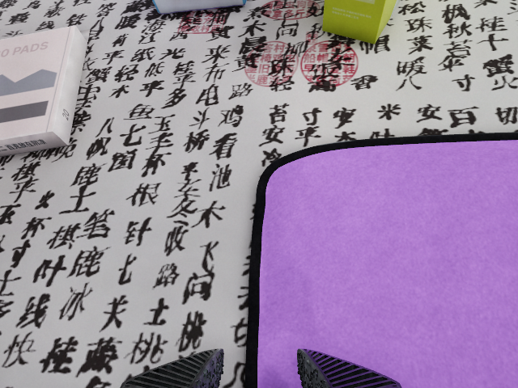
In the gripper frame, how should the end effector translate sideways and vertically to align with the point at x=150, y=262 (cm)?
left by 7.4 centimetres, up by 3.5 centimetres
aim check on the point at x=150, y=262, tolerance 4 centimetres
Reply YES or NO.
NO
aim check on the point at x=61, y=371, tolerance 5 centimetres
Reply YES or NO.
NO
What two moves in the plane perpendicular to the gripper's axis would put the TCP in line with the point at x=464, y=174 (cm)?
right by 13.5 centimetres, up by 9.4 centimetres
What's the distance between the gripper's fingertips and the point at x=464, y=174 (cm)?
17.5 centimetres
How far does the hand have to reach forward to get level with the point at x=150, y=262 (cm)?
6.4 centimetres
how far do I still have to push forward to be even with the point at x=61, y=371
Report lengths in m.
0.041 metres
